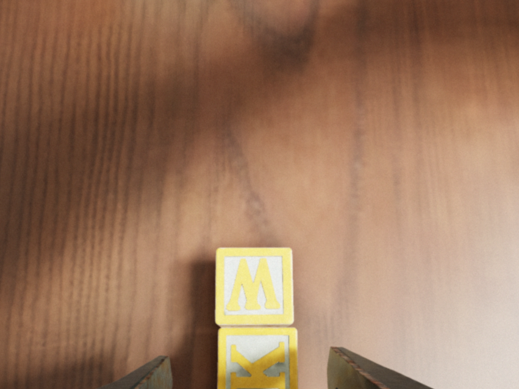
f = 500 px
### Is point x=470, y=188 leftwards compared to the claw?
no

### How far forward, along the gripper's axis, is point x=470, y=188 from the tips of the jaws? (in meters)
About 0.08 m.

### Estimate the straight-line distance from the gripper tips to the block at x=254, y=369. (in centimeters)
It measures 1 cm.

